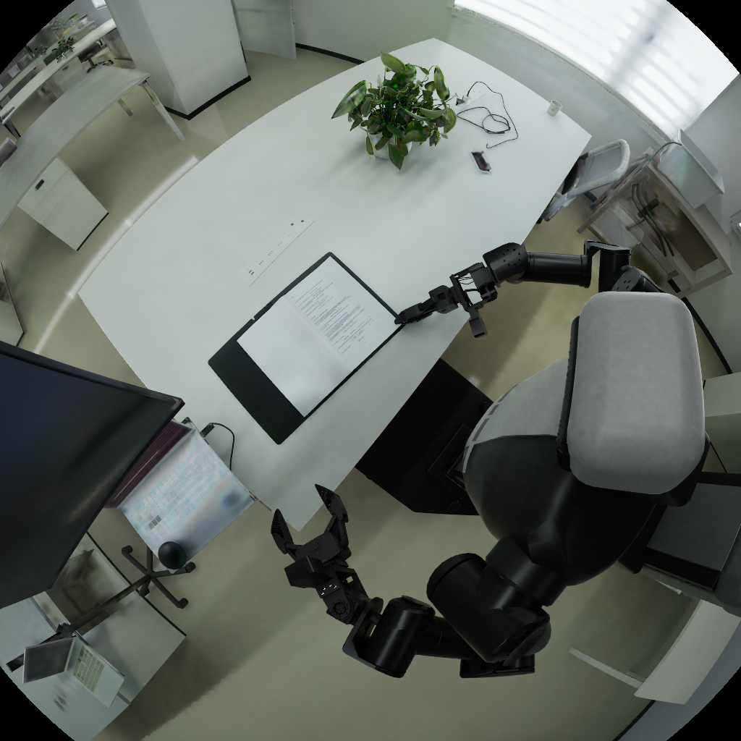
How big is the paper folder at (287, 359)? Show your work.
Physical span ~ 49.0 cm
Endpoints: (241, 404), (366, 285)
Span in the image = sqrt((366 - 241)**2 + (404 - 285)**2) = 173 px
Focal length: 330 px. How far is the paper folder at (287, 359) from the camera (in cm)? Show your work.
Depth = focal length * physical span / span in the image = 330 * 49.0 / 173 = 93.5 cm
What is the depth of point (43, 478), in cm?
23.5
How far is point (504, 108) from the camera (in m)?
1.13
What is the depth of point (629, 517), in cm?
24.6
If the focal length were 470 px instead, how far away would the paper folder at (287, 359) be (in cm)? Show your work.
Depth = focal length * physical span / span in the image = 470 * 49.0 / 173 = 133.1 cm
